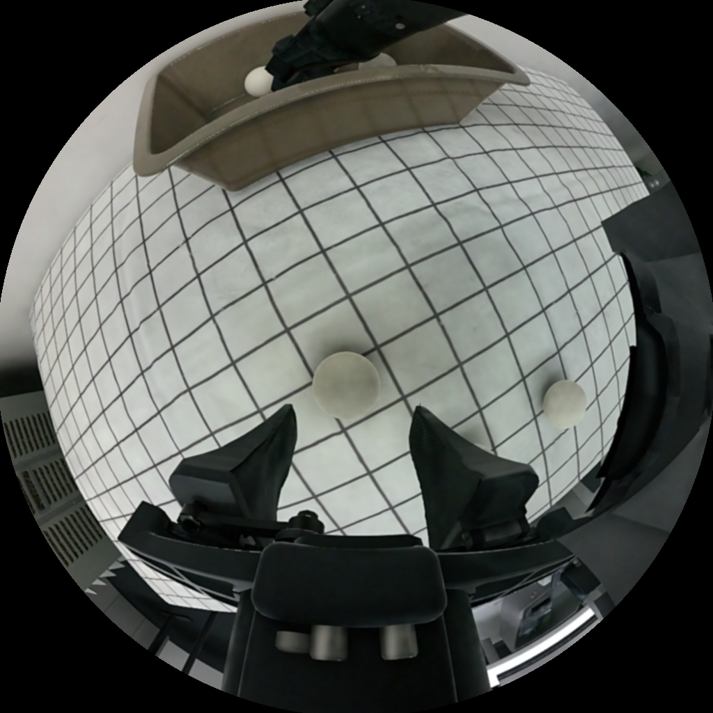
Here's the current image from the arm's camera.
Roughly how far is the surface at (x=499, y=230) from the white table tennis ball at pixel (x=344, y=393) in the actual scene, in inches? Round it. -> ~7 in.
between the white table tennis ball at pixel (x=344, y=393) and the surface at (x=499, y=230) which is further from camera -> The surface at (x=499, y=230).
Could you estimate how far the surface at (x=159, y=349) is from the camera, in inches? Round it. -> ~6 in.
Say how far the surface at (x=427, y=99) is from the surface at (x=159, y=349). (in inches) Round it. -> ~12 in.
